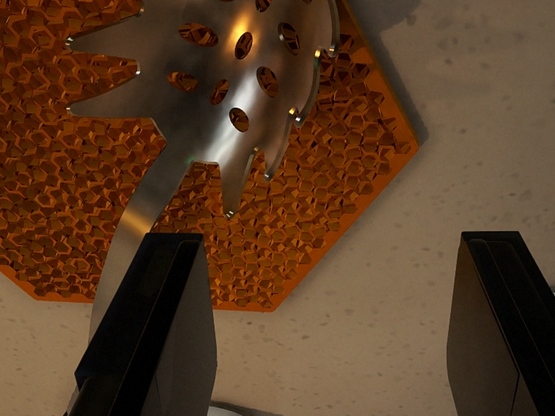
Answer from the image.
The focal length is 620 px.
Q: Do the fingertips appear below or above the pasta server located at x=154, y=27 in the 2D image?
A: In the 2D image, the fingertips are below the pasta server located at x=154, y=27.
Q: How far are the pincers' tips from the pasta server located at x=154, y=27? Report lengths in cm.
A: About 11.4 cm from the pasta server located at x=154, y=27.
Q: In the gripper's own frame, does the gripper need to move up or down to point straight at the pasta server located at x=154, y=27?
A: In gripper coordinates, the vertical direction toward the pasta server located at x=154, y=27 is up.
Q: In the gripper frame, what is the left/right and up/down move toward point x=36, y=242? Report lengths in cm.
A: In the end effector's frame, pointing the fingers straight at point x=36, y=242 calls for a shift of 10.7 cm to the left and 7.3 cm down.
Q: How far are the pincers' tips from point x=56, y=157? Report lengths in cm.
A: About 15.7 cm from point x=56, y=157.
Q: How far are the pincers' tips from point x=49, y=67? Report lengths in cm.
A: About 14.9 cm from point x=49, y=67.
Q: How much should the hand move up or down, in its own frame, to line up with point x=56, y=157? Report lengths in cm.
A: The gripper's vertical error to point x=56, y=157, expressed in its own frame, is 3.5 cm down.
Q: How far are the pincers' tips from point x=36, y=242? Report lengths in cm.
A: About 18.6 cm from point x=36, y=242.
